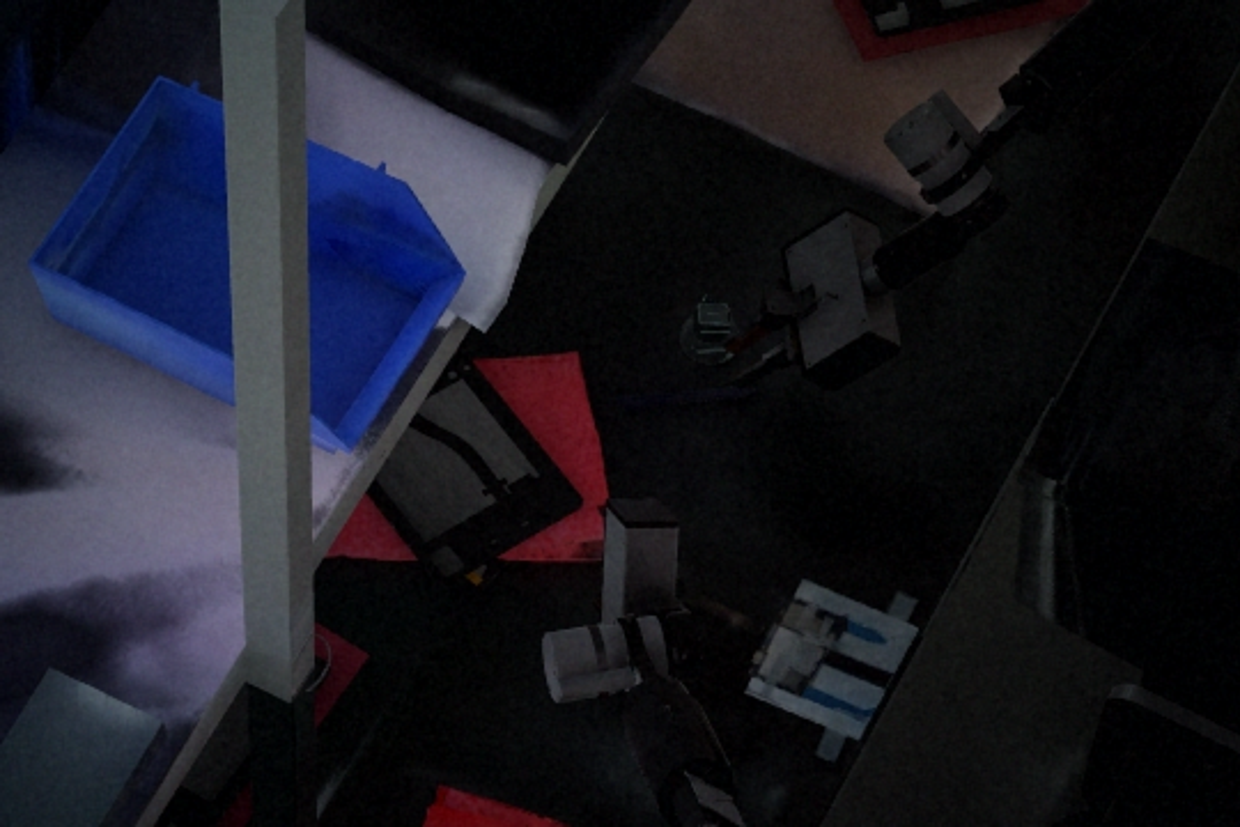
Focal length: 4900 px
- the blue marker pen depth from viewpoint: 4.52 meters
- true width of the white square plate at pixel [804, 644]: 0.12 meters
